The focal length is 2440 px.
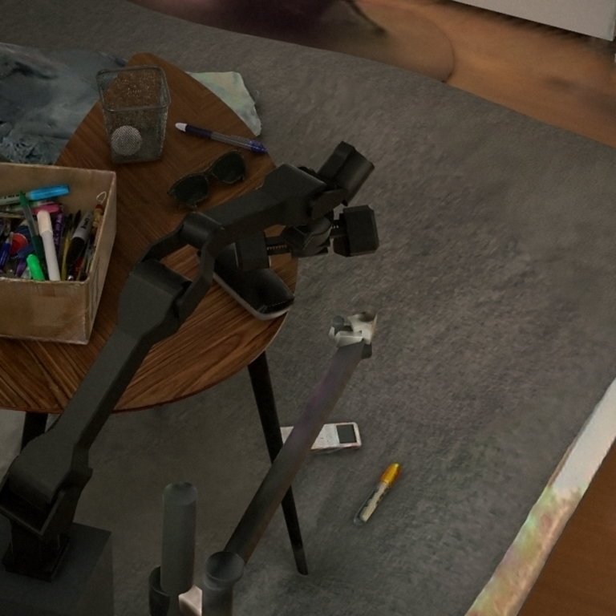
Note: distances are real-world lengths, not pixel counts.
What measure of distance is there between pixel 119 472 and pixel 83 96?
2.820 feet

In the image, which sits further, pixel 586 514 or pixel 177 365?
pixel 586 514

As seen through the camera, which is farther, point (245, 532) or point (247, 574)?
point (247, 574)

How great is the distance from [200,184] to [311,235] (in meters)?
0.406

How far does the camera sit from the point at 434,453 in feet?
12.376

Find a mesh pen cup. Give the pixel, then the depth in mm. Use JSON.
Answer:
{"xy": [149, 153], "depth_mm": 3502}

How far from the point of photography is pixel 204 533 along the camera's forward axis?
11.819ft

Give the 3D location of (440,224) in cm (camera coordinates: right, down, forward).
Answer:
(22.7, -14.2, 417.3)

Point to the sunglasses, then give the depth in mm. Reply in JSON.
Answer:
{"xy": [188, 188], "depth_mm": 3415}

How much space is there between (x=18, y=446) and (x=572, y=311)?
100.8 cm

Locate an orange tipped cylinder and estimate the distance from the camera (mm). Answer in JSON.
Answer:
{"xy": [375, 495], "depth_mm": 3676}

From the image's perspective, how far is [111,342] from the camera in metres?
2.867

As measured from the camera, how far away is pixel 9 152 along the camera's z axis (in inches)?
163.45

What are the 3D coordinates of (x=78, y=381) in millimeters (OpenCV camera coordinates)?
(-297, 95, 3160)

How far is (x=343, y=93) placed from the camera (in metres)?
4.453

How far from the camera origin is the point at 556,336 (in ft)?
13.144

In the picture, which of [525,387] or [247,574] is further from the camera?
[525,387]

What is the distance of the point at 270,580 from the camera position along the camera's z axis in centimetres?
355.1

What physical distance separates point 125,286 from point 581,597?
158.2 centimetres

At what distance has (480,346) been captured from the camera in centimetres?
395.4
